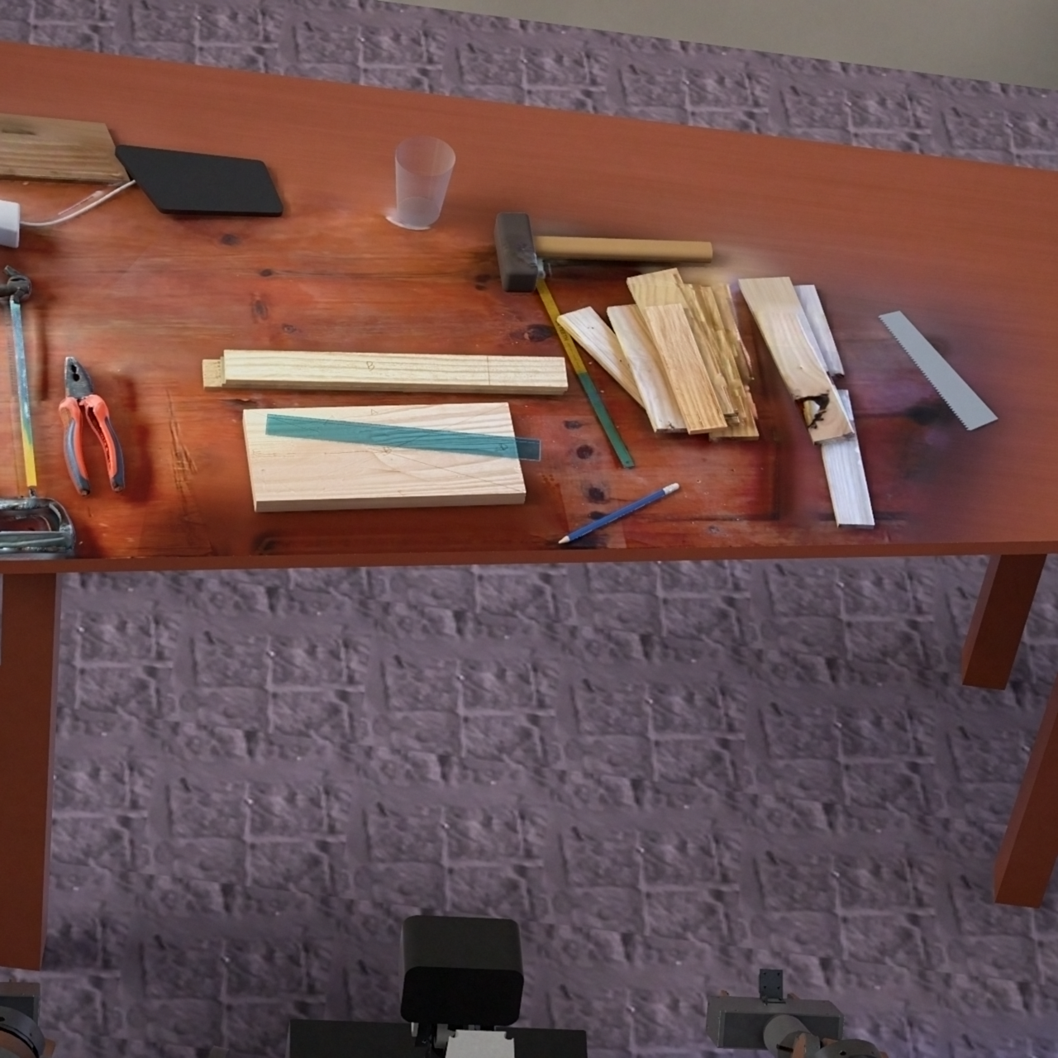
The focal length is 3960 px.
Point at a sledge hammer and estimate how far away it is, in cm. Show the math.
Position in the image: (515, 276)
Edges: (496, 252), (712, 252)
Size in the image = 712 - 496 = 216 px
Actual size ≈ 26.7 cm
Depth = focal length · actual size / size in the image = 3960 · 26.7 / 216 = 489.5 cm
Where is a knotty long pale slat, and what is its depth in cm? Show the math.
Position in the image: (803, 382)
Edges: (776, 367), (819, 347)
Size in the image = √((819 - 776)² + (367 - 347)²) = 47 px
Actual size ≈ 5.8 cm
Depth = focal length · actual size / size in the image = 3960 · 5.8 / 47 = 488.7 cm
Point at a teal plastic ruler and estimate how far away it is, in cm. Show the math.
Position in the image: (450, 443)
Edges: (266, 424), (540, 450)
Size in the image = √((540 - 266)² + (450 - 424)²) = 275 px
Actual size ≈ 31.3 cm
Depth = focal length · actual size / size in the image = 3960 · 31.3 / 275 = 450.7 cm
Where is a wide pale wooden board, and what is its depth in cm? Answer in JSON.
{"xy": [302, 473], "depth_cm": 444.6}
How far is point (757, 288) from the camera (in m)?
4.752
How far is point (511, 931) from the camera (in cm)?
359.4
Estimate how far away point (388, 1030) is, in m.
3.770
